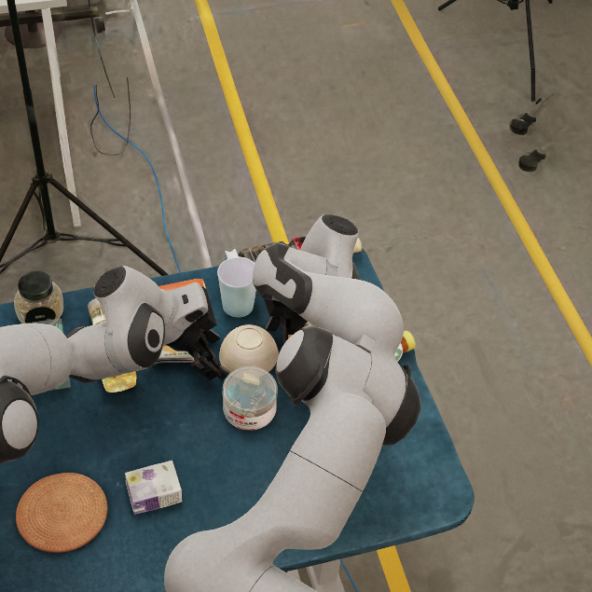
| estimated 3D distance, the round coaster at 62,498 to the light blue cup at 230,277 (metres) | 0.57 |
| the light blue cup at 230,277 z-depth (metres) | 2.18 |
| sensor-to-round coaster at 62,498 distance (metres) | 1.88 |
| estimated 3D distance, the point at 359,395 to the point at 22,384 (metres) | 0.48 |
| depth reading for the point at 316,582 (metres) | 2.68 |
| the point at 44,489 rearward offset from the point at 279,542 (metres) | 0.51 |
| camera range to the point at 325,221 (metres) | 1.89 |
| camera-to-point at 240,367 distance (metres) | 2.07 |
